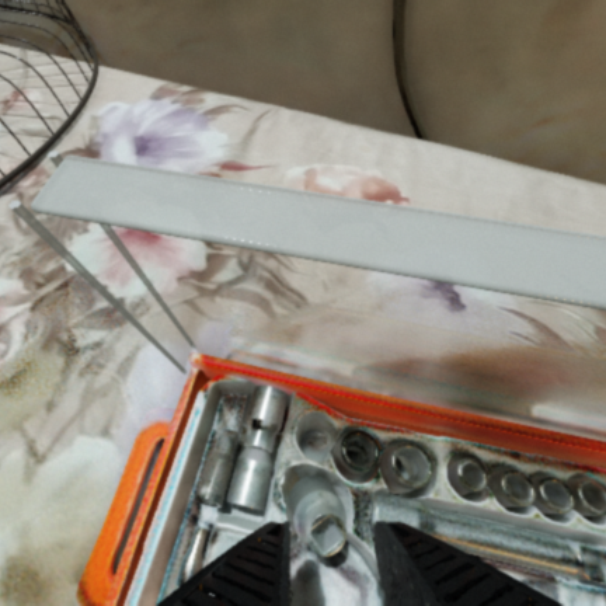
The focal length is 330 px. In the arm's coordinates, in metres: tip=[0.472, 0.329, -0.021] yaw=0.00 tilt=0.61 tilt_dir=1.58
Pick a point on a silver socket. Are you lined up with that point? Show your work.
Silver socket: pixel (317, 505)
Spot straight below the gripper: (316, 526)
Offset right in the picture ~ -0.001 m
Offset up in the picture ~ 0.006 m
Picture right, in the arm's axes = (cos(yaw), sin(yaw)) = (cos(0.00), sin(0.00)) = (1.000, 0.000)
Picture up, in the arm's axes = (-sin(yaw), cos(yaw)) = (0.000, 1.000)
Move = offset right * picture right + offset up * picture up = -0.001 * (1.000, 0.000) + 0.006 * (0.000, 1.000) = (-0.001, 0.006) m
Goal = tip + move = (0.472, 0.329) + (-0.001, 0.006) = (0.471, 0.335) m
Length of the move = sqrt((-0.001)**2 + 0.006**2) = 0.006 m
Lined up (within 0.02 m)? 0.006 < 0.02, so yes
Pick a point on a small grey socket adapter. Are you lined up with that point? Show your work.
Small grey socket adapter: pixel (219, 458)
Spot straight below the gripper: (316, 526)
Offset right in the picture ~ -0.034 m
Offset up in the picture ~ 0.020 m
Picture right, in the arm's axes = (cos(yaw), sin(yaw)) = (cos(0.00), sin(0.00)) = (1.000, 0.000)
Picture up, in the arm's axes = (-sin(yaw), cos(yaw)) = (0.000, 1.000)
Move = offset right * picture right + offset up * picture up = -0.034 * (1.000, 0.000) + 0.020 * (0.000, 1.000) = (-0.034, 0.020) m
Goal = tip + move = (0.472, 0.329) + (-0.034, 0.020) = (0.438, 0.349) m
Length of the move = sqrt((-0.034)**2 + 0.020**2) = 0.039 m
Lined up (within 0.02 m)? 0.039 >= 0.02, so no
